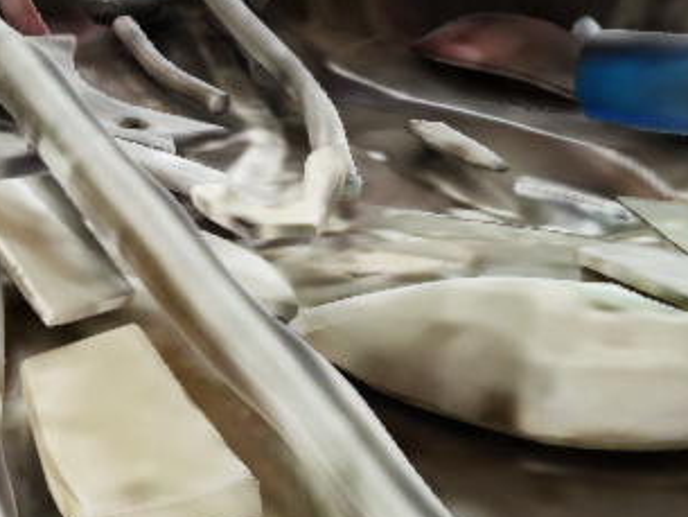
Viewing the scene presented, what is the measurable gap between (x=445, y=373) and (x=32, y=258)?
5.8 centimetres

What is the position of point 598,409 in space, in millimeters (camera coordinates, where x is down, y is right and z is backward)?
(17, 29, -172)

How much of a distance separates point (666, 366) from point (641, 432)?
1.0 cm

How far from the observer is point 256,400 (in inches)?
6.83

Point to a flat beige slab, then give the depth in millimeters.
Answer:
[519,378], 176 millimeters

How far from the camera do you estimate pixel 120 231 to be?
0.20 m

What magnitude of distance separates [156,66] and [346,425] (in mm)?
168

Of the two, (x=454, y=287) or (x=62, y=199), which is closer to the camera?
(x=454, y=287)

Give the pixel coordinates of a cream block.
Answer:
(111, 425)

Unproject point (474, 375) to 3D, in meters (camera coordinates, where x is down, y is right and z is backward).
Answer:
(0.014, 0.016, -0.179)

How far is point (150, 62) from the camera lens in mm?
318

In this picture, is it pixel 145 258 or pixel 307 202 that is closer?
pixel 145 258

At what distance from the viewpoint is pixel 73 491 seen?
0.17 meters

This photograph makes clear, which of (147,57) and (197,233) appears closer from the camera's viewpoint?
(197,233)

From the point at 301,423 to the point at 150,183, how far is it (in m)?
0.05

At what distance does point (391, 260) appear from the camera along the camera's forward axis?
0.790 feet

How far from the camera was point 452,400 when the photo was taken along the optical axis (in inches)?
7.07

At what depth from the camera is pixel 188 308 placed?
0.605ft

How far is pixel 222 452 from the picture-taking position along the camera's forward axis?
6.78 inches
